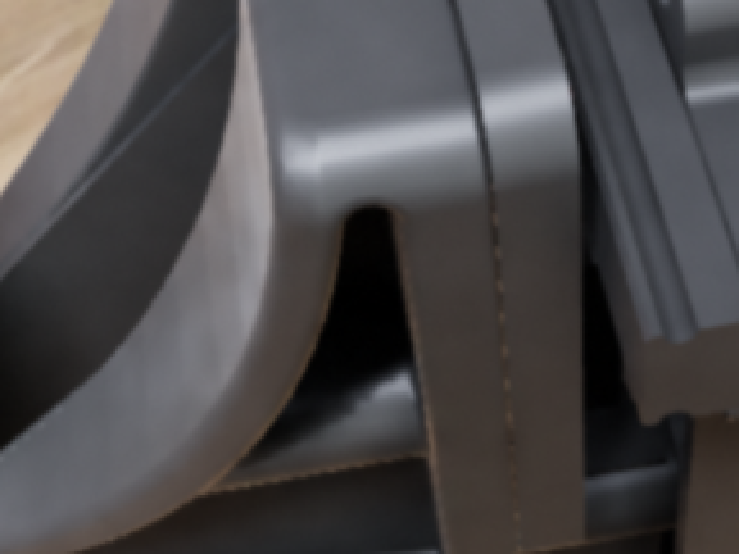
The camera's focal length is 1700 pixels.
How much distance separates the camera from the spot at (34, 60), in cm? No need to be exact.
30
Depth order question: does the spot at (650, 550) come after the spot at (127, 327) going away from the camera?
No.
Find the distance between the spot at (50, 252) and the camera. Give it in cm. No need to be exact.
16
The spot at (588, 173) to the spot at (50, 252), how far, in cm? No need to be exact.
7
I'd like the distance from the camera to the spot at (588, 173). Give it in cm. No need to be exact.
10
I'd like to know the distance between the spot at (432, 91) and the spot at (34, 60). Give it in cm. No need to be exact.
22
Is it more than 4 cm from the camera to the spot at (432, 91)?
Yes.
The spot at (586, 114) is less than 7.8 cm from camera, true?
No.
